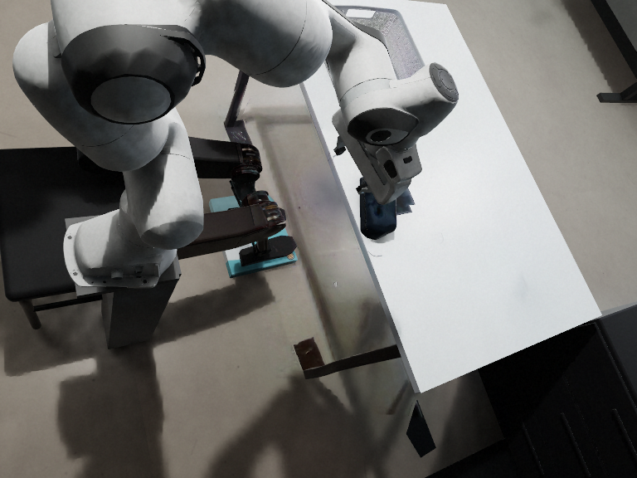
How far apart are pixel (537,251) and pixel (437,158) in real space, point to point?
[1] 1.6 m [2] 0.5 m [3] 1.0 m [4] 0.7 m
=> 2
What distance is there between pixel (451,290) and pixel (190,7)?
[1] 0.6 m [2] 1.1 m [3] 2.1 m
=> 2
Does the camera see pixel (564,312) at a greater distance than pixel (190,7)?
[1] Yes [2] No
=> 1
